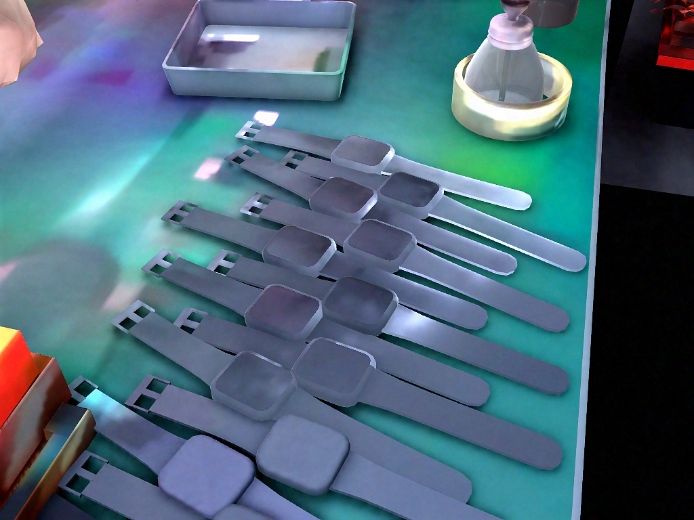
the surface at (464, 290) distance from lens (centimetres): 51
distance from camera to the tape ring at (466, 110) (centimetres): 64
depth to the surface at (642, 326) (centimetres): 108
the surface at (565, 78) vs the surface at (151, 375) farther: surface at (565, 78)
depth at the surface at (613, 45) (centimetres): 181
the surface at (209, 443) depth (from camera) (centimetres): 42
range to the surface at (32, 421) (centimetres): 40
